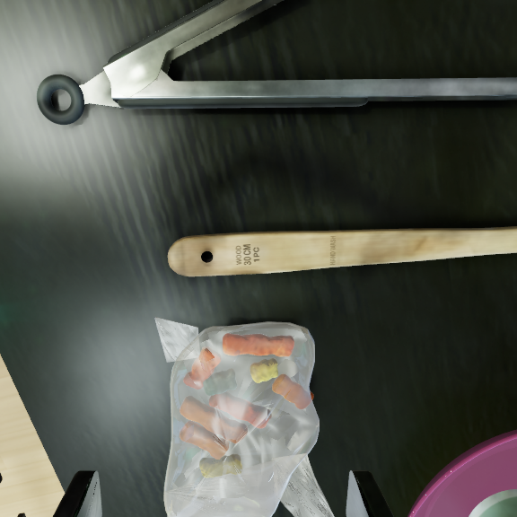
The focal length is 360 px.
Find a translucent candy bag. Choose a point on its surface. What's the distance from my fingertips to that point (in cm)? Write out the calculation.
Where the fingertips would meet: pixel (223, 465), depth ≈ 13.8 cm
Translucent candy bag: pixel (229, 431), depth ≈ 19.8 cm
Forward = object depth - fingertip depth = 19.8 - 13.8 = 6.0 cm
Right of the fingertips ≈ 0.3 cm
Down from the fingertips ≈ 1.5 cm
Straight-line distance = √(forward² + right² + down²) = √(6.0² + 0.3² + 1.5²) = 6.2 cm
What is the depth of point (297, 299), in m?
0.211
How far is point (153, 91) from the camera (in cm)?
17.1
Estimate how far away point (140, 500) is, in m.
0.244
